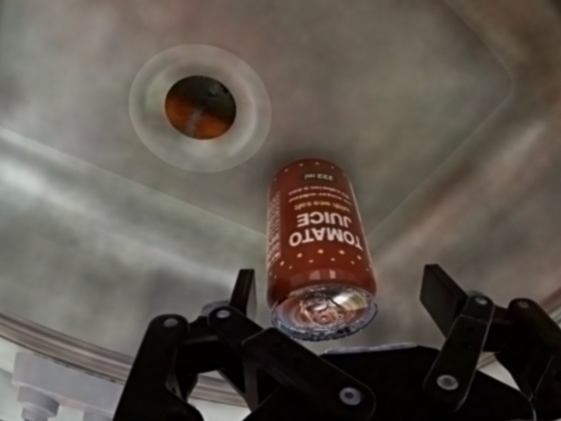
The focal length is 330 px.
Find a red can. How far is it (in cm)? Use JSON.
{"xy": [333, 264], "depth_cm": 14.6}
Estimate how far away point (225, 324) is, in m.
0.105
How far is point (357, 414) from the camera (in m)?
0.065
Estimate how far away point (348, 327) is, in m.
0.176
